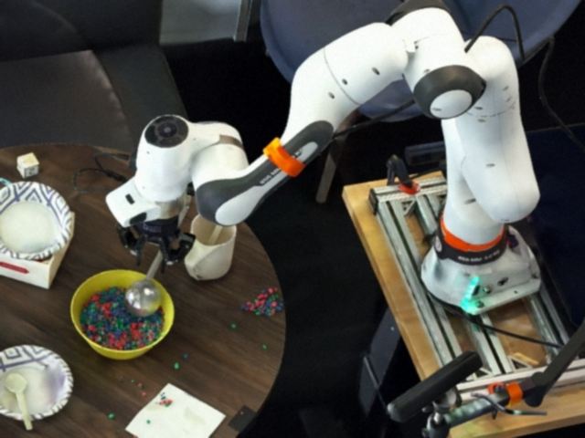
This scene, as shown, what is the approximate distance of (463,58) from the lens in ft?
11.009

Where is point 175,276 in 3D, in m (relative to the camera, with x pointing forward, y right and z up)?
(3.747, -0.207, -0.102)

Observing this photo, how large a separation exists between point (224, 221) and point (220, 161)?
0.096 m

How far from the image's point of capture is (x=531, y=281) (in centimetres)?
392.6

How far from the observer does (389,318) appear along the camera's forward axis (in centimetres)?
493.8

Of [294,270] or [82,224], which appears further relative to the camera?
[294,270]

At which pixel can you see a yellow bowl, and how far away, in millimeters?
(118, 281), 3663 millimeters

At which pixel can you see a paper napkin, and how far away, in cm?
[188, 413], 355.7 cm

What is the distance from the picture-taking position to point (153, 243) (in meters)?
3.605

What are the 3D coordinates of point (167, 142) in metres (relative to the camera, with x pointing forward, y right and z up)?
(3.380, -0.200, 0.122)

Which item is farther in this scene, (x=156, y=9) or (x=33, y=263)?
(x=156, y=9)

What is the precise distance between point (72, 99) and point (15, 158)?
3.320 feet

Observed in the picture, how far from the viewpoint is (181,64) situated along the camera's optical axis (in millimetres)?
5493

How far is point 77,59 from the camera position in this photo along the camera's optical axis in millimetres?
4959

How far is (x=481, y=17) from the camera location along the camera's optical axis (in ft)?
17.339

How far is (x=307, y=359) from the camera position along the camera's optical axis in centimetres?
494.9

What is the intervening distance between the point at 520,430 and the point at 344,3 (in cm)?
175.9

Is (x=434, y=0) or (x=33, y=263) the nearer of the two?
(x=434, y=0)

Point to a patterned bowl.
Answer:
(23,236)

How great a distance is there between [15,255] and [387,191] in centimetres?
79.7

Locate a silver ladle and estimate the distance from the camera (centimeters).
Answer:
(145,297), 361.1 centimeters
